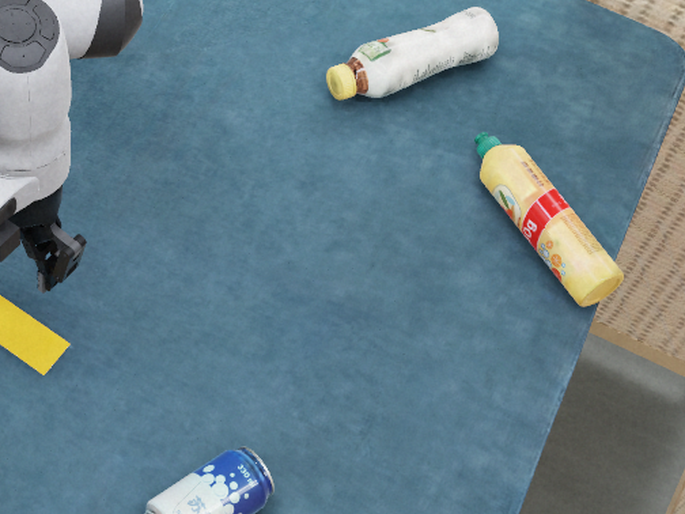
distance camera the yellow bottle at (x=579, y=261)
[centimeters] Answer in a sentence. The yellow bottle at (x=579, y=261) has a depth from the camera of 145 centimetres.
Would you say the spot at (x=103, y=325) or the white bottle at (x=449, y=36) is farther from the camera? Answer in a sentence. Of the spot at (x=103, y=325) and the white bottle at (x=449, y=36), the more distant from the viewpoint is the white bottle at (x=449, y=36).
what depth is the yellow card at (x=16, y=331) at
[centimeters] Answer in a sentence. Looking through the camera, the yellow card at (x=16, y=331) is about 134 centimetres away.
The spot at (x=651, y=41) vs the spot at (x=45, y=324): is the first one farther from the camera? yes
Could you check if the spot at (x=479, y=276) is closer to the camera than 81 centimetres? no
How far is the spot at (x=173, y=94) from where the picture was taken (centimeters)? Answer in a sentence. The spot at (x=173, y=94) sits 155 centimetres from the camera.
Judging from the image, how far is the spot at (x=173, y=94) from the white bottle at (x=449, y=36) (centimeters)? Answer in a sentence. The Euclidean distance from the spot at (x=173, y=94) to the white bottle at (x=449, y=36) measures 34 centimetres.
